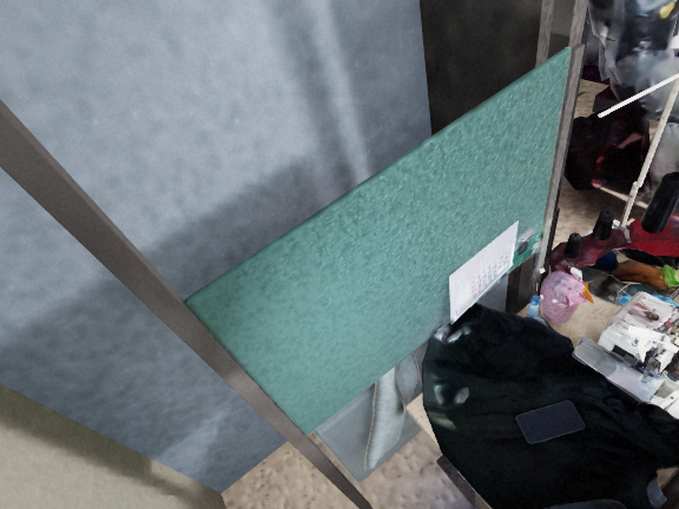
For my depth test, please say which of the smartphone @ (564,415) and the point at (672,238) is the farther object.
the point at (672,238)
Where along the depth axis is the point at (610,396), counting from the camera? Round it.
approx. 1.17 m
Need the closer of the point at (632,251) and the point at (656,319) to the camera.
the point at (656,319)
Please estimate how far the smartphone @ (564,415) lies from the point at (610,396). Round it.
approx. 0.16 m
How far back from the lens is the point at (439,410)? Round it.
approx. 1.25 m
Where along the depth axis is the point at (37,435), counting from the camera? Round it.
approx. 1.07 m
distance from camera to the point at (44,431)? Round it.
approx. 1.10 m
